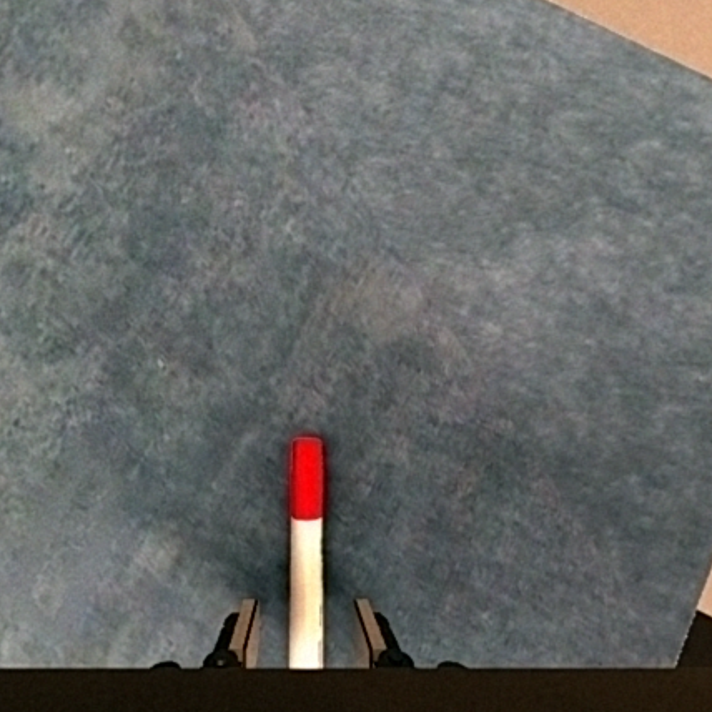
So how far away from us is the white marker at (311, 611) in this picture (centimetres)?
About 16.4 cm

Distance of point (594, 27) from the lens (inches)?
About 10.1 in

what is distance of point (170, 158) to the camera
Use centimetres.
About 19.3 cm

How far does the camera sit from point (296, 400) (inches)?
About 7.5 in

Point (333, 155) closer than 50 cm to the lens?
Yes

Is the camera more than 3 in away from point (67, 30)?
Yes

